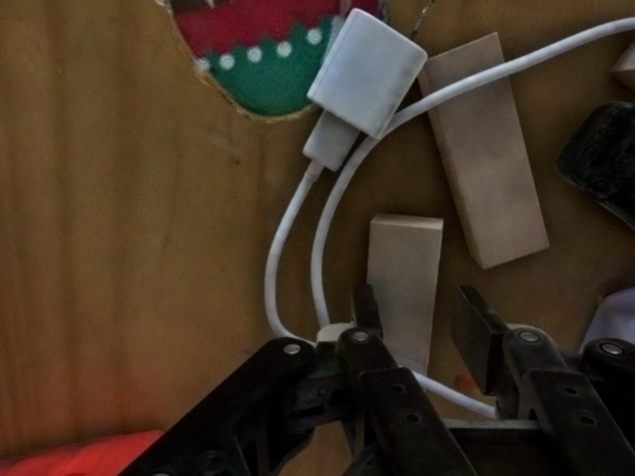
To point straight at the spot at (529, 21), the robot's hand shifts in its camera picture up.
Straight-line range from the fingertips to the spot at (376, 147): six centimetres.
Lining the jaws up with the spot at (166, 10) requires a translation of nine centimetres to the left and ten centimetres up.
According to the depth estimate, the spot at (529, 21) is fifteen centimetres from the camera.
